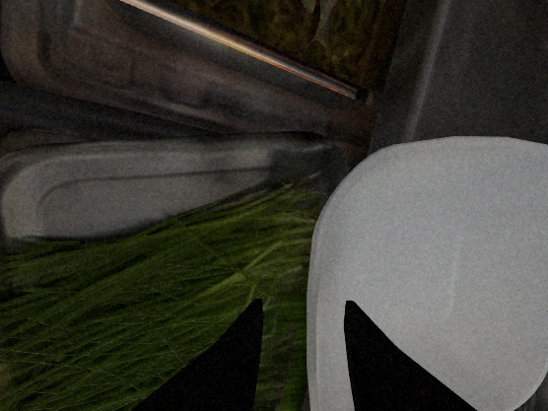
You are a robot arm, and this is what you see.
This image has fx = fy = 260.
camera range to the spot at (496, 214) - 147 mm.
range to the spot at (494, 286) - 153 mm.
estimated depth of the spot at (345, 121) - 333 mm.
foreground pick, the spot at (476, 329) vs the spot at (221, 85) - The spot at (476, 329).
